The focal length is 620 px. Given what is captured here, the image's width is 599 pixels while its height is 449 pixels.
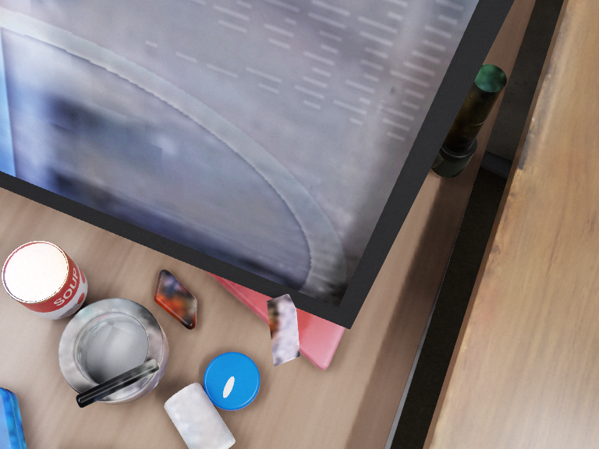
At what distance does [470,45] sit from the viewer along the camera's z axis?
371 mm

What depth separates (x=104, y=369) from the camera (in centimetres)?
68.5

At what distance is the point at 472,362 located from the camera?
0.599m

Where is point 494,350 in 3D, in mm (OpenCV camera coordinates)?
(191, 123, 605)

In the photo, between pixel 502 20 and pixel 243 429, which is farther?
pixel 243 429

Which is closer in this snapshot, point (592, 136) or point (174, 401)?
point (174, 401)

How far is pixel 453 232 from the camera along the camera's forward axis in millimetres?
775

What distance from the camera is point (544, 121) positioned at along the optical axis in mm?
703

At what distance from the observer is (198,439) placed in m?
0.628

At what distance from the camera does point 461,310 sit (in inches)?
60.77

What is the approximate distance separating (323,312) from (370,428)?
198 millimetres

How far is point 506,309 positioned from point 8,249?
564 millimetres

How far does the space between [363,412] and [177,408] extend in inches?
8.04

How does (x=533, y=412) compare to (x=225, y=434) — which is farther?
(x=225, y=434)

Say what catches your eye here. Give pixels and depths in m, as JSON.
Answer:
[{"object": "glossy parallelogram block", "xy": [170, 302], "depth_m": 0.704}, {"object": "blue tin", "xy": [228, 379], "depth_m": 0.673}]

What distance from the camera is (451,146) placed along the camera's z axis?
73.2cm

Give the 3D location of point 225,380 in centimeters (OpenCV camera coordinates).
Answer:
(-8.0, 16.9, 67.2)
